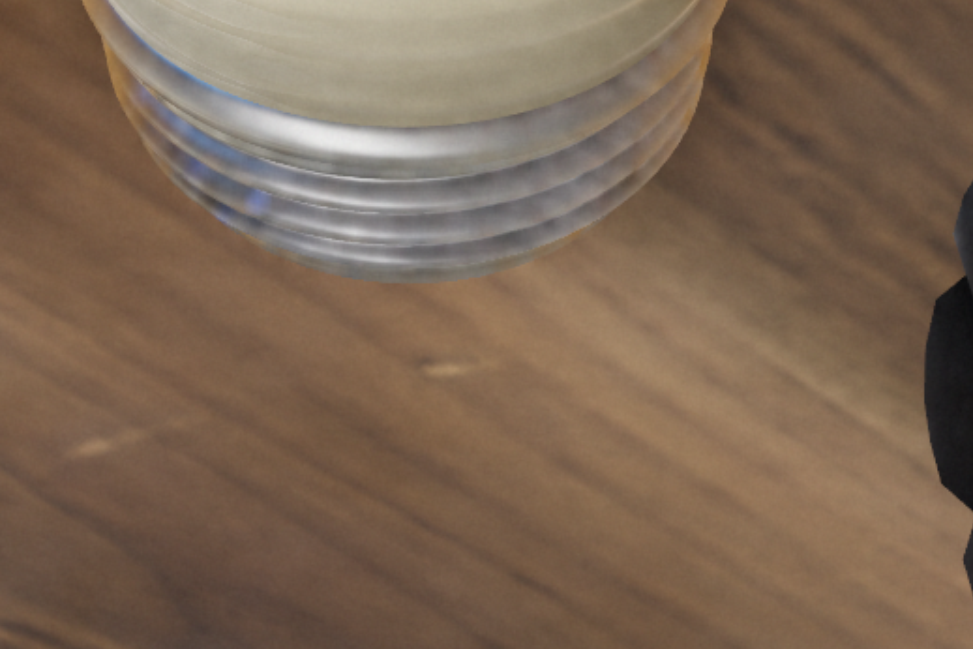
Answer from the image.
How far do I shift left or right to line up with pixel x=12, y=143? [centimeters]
left by 3.3

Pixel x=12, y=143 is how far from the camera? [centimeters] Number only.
14.4

